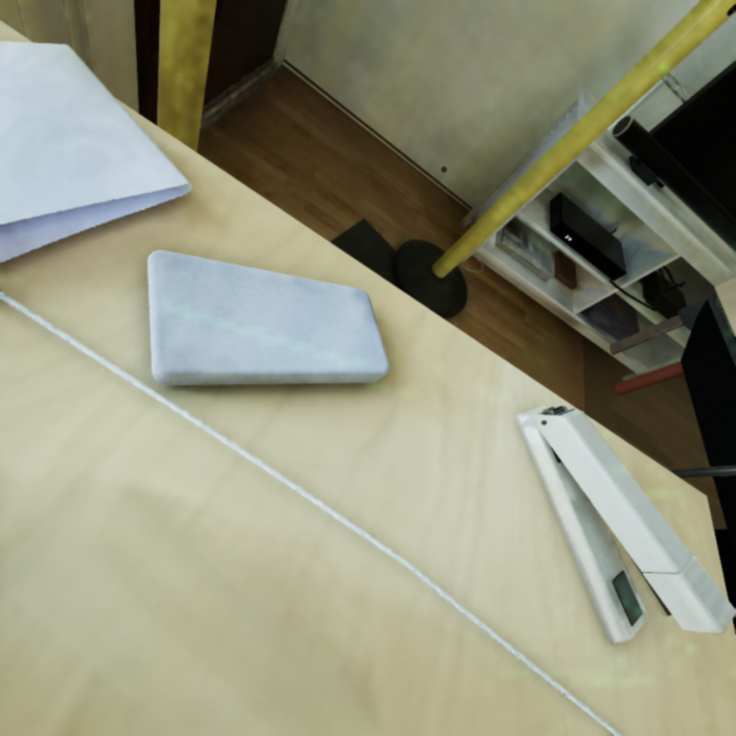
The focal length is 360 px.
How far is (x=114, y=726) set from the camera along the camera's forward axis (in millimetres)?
109

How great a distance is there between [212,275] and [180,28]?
1.738ft

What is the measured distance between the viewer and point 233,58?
1.167 meters

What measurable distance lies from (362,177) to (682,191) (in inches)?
42.78

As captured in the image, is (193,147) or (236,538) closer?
(236,538)

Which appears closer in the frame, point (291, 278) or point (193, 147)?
point (291, 278)

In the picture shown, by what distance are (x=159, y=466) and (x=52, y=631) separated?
0.054 m

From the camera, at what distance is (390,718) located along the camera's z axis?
5.67 inches

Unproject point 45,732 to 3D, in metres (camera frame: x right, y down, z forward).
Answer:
(-0.091, 0.103, 0.103)

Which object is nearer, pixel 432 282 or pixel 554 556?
pixel 554 556

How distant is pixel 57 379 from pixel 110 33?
907 mm

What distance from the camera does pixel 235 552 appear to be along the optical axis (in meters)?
0.141

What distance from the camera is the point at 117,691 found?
0.112 metres

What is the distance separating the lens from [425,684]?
0.508ft

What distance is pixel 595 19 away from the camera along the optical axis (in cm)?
115.9

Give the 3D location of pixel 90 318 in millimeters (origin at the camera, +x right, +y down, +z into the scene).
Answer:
(-113, -20, 148)

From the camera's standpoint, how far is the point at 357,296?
0.199 meters
